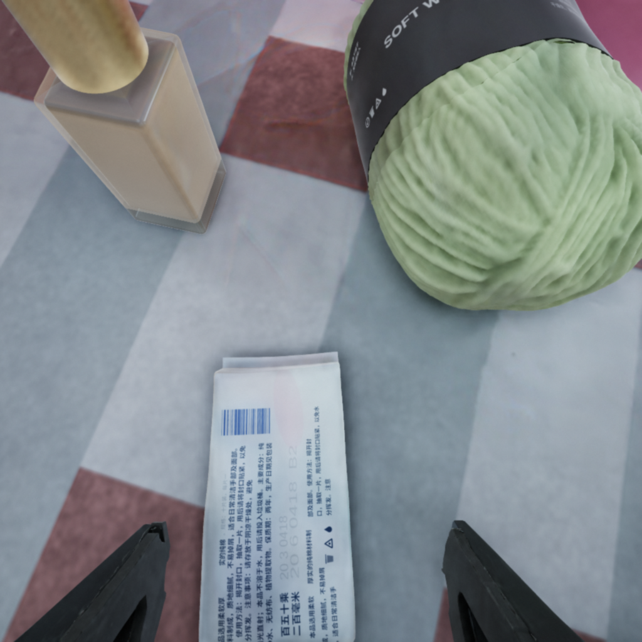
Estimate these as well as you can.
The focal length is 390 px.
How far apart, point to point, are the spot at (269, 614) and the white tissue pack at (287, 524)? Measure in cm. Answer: About 2.3 centimeters, straight-line.
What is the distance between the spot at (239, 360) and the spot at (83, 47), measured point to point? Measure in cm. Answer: Estimated: 9.4 centimeters.
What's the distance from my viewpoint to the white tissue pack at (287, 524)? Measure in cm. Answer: 11.4 centimeters, roughly.
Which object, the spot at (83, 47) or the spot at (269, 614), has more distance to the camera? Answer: That's the spot at (269, 614).
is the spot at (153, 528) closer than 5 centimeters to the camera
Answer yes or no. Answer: no
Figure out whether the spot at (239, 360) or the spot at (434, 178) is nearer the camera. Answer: The spot at (434, 178) is in front.
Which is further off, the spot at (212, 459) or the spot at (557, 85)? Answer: The spot at (212, 459) is deeper.
